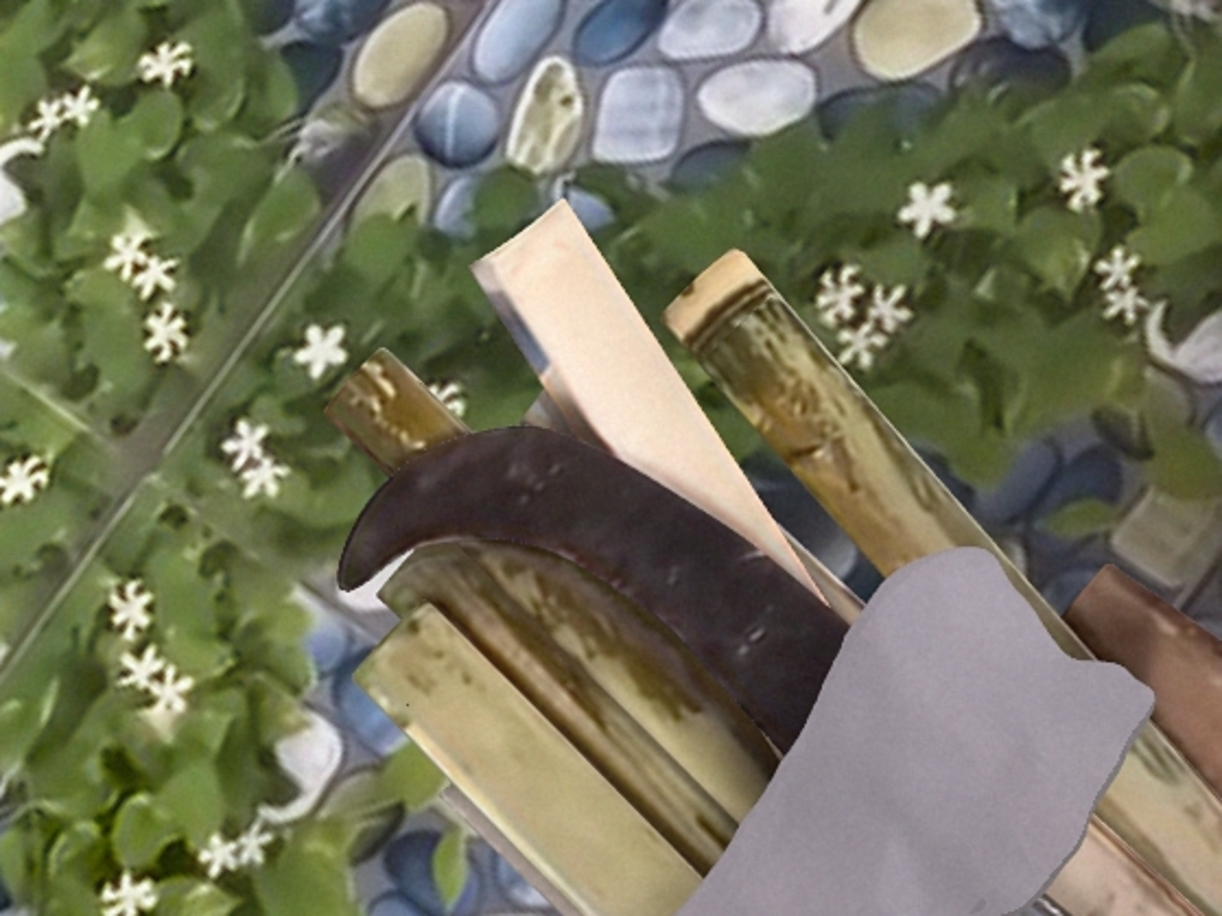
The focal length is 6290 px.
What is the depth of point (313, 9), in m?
2.541
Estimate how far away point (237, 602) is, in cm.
245.8
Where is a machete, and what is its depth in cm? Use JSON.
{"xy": [510, 486], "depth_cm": 208.7}
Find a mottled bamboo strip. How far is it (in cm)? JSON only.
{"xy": [720, 311], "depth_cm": 210.1}
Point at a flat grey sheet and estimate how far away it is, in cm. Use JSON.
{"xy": [914, 702], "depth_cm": 191.3}
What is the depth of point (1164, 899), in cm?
194.6
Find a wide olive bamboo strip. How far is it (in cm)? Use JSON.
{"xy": [565, 794], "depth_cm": 204.8}
